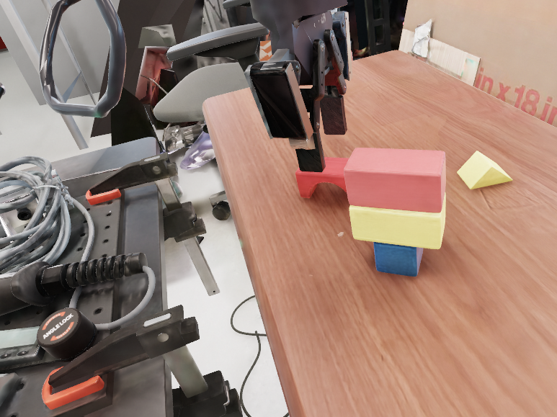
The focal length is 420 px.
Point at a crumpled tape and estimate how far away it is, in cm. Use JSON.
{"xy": [421, 32], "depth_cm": 68.7}
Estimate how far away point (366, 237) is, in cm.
29.2
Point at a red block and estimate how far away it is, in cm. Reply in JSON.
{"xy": [399, 171], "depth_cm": 25.5}
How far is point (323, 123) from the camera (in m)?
0.40
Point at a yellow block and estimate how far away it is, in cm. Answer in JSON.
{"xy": [402, 225], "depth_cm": 27.5}
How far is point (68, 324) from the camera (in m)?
0.32
